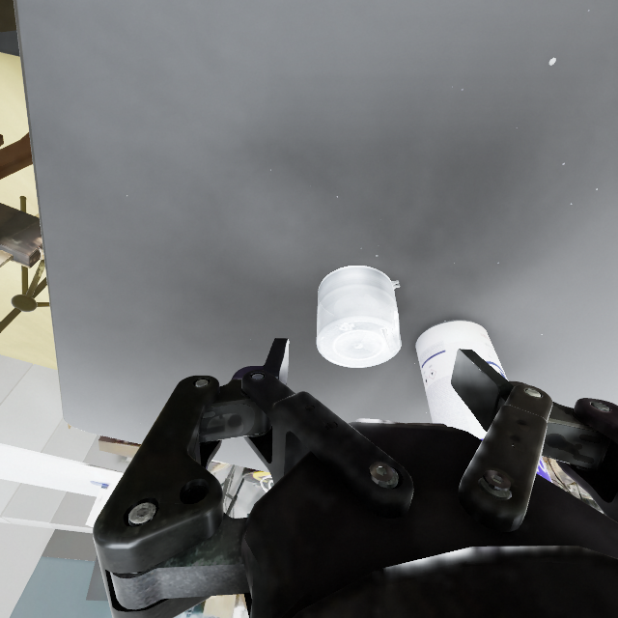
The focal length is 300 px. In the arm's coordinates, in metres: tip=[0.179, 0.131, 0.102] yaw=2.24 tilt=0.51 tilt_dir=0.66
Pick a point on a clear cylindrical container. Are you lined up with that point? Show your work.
Clear cylindrical container: at (358, 304)
Spot straight below the gripper: (363, 317)
Error right in the image ≈ -0.003 m
Error up in the image ≈ 0.000 m
Image right, in the arm's axes = (cos(yaw), sin(yaw)) = (cos(2.24), sin(2.24)) = (-0.620, 0.784)
Image up, in the arm's axes = (-sin(yaw), cos(yaw)) = (-0.784, -0.620)
Move = error right × image right + error up × image up = -0.003 × (-0.620, 0.784) + 0.000 × (-0.784, -0.620) = (0.002, -0.002) m
New position = tip + move = (0.179, 0.131) + (0.002, -0.002) = (0.181, 0.129) m
Length of the move = √(0.002² + (-0.002)²) = 0.003 m
Lined up (within 0.02 m)? 0.003 < 0.02, so yes
